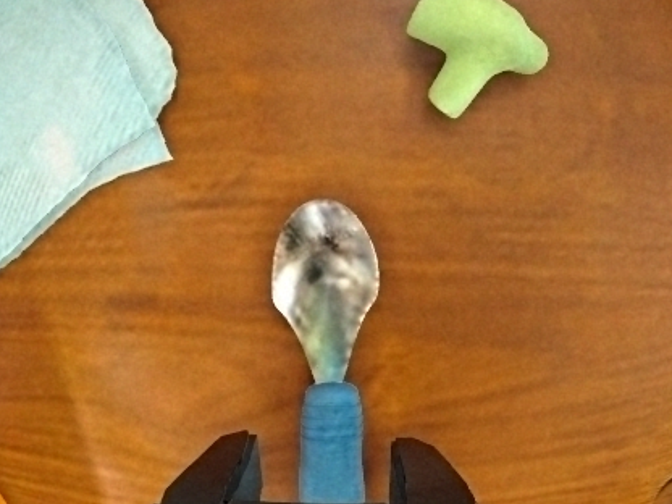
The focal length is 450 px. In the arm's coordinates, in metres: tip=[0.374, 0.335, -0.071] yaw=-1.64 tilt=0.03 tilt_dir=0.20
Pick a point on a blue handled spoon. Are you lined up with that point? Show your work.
Blue handled spoon: pixel (343, 285)
Spot straight below the gripper: (325, 446)
Offset right in the image ≈ 0.006 m
Offset up in the image ≈ 0.054 m
Image right, in the arm's axes = (cos(yaw), sin(yaw)) = (cos(-1.64), sin(-1.64)) = (-0.069, -0.998)
Image up, in the arm's axes = (-sin(yaw), cos(yaw)) = (0.998, -0.069)
Move = offset right × image right + offset up × image up = 0.006 × (-0.069, -0.998) + 0.054 × (0.998, -0.069) = (0.053, -0.010) m
Target = tip + move = (0.374, 0.335) + (0.053, -0.010) = (0.427, 0.325) m
Distance to move = √(0.053² + (-0.010)²) = 0.054 m
Lined up (within 0.02 m)? 0.054 ≥ 0.02, so no
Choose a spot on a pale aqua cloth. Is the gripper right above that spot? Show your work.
Pale aqua cloth: pixel (94, 76)
Spot straight below the gripper: (325, 446)
Offset right in the image ≈ -0.075 m
Offset up in the image ≈ 0.122 m
Image right, in the arm's axes = (cos(yaw), sin(yaw)) = (cos(-1.64), sin(-1.64)) = (-0.069, -0.998)
Image up, in the arm's axes = (-sin(yaw), cos(yaw)) = (0.998, -0.069)
Move = offset right × image right + offset up × image up = -0.075 × (-0.069, -0.998) + 0.122 × (0.998, -0.069) = (0.127, 0.066) m
Target = tip + move = (0.374, 0.335) + (0.127, 0.066) = (0.501, 0.401) m
Distance to move = √(0.127² + 0.066²) = 0.143 m
Lined up (within 0.02 m)? 0.143 ≥ 0.02, so no
